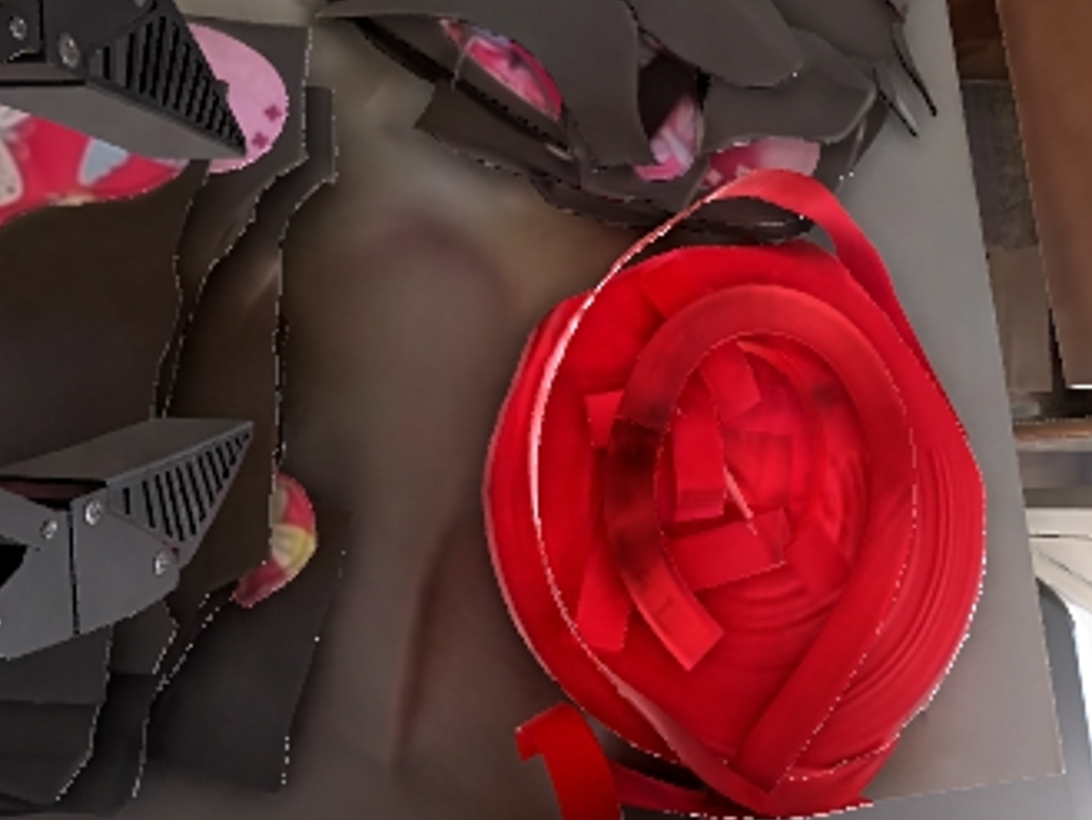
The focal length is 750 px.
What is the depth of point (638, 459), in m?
0.26
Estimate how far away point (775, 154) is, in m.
0.32
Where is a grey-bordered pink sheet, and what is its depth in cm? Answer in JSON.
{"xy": [230, 187], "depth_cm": 25.3}
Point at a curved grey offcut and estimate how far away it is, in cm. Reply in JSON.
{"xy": [579, 18], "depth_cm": 30.4}
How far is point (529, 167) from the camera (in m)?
0.30
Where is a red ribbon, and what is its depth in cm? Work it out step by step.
Pixel: (761, 463)
Opposite edges: (610, 265), (869, 783)
Size in the image = sqrt((869 - 610)^2 + (783 - 265)^2) = 579 px
Actual size ≈ 21.4 cm
Depth = focal length * actual size / size in the image = 750 * 21.4 / 579 = 27.7 cm
